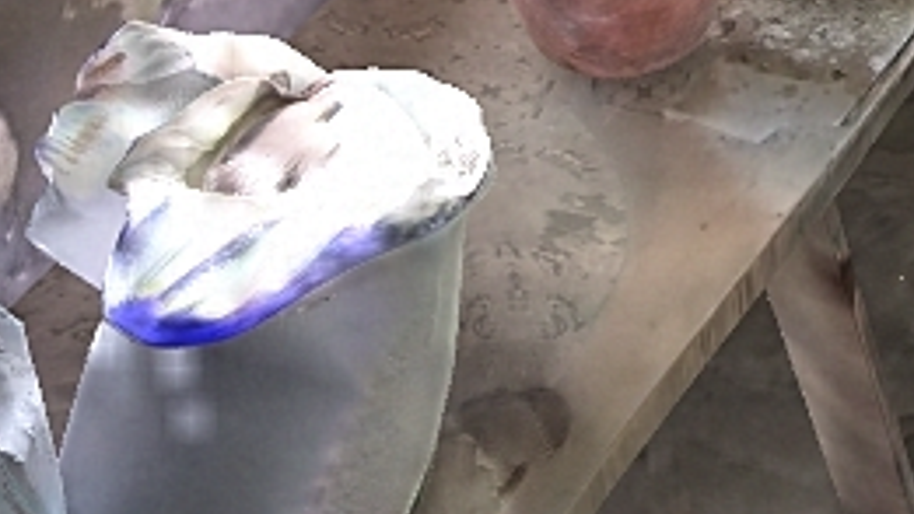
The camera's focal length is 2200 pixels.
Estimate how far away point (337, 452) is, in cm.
164.9
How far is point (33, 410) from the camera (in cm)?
166.6
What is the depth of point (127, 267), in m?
1.660
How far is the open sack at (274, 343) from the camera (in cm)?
171.5
